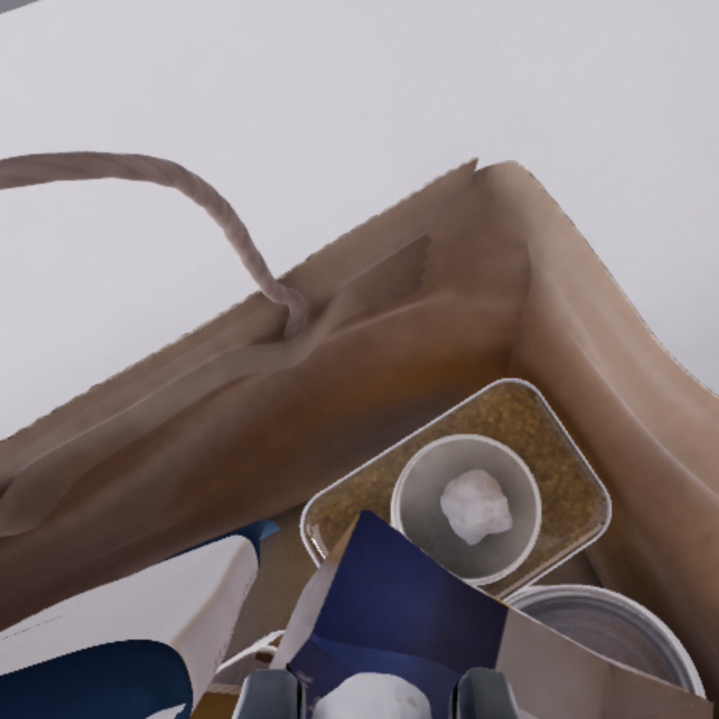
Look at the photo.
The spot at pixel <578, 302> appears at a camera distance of 21cm.
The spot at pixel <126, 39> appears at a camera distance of 47cm.
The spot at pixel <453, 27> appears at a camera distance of 48cm.
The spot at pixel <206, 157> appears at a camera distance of 46cm.
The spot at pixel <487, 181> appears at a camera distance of 20cm.
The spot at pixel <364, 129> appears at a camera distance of 47cm.
